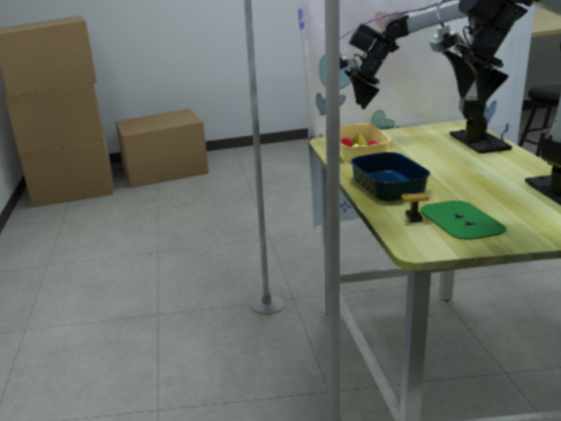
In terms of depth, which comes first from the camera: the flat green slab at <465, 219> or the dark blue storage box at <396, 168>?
The closer one is the flat green slab.

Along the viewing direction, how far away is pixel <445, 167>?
1.94 meters from the camera.

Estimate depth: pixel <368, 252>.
Roughly 3.00 meters from the viewpoint.

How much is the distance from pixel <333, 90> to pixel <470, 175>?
It's about 0.88 meters.

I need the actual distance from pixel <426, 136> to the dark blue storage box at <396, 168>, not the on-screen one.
My estimate is 0.36 meters.

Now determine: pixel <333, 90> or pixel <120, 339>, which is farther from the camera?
The more distant is pixel <120, 339>.

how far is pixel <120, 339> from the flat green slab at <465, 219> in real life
1.46 meters or so.

